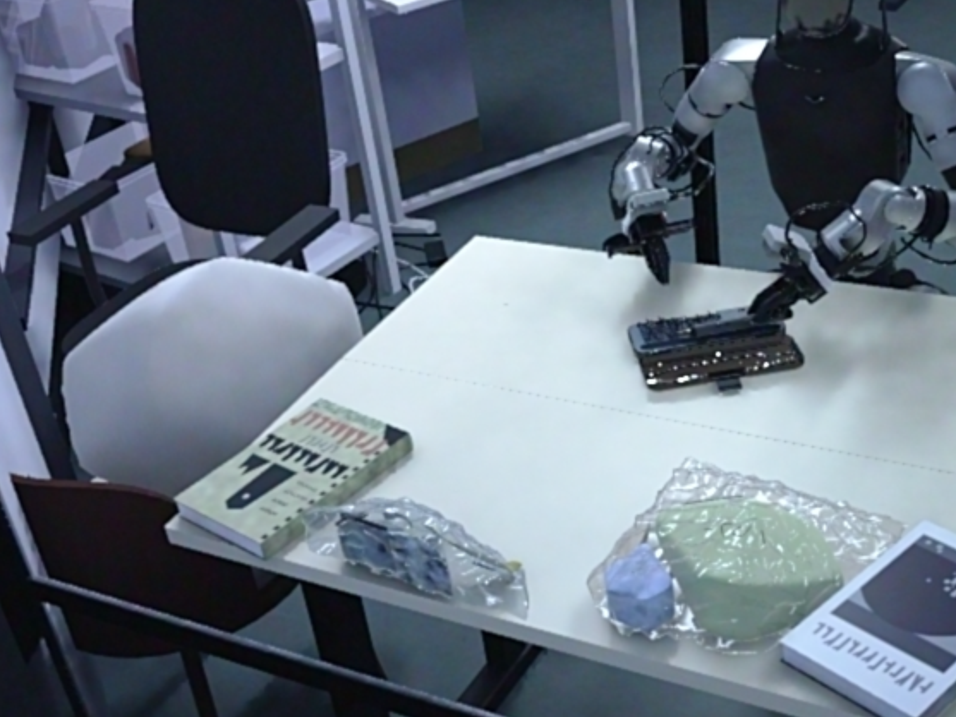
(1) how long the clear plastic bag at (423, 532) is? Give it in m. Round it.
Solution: 0.3 meters.
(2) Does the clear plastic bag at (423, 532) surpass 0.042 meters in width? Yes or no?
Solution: Yes.
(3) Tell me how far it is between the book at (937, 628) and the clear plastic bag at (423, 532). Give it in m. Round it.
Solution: 0.5 meters.
